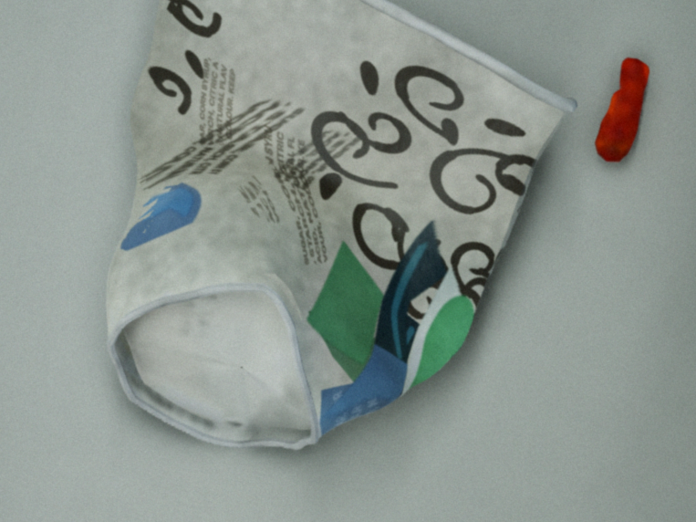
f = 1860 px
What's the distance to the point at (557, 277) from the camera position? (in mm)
480
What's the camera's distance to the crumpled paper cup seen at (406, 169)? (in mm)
447
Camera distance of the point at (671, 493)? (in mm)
469
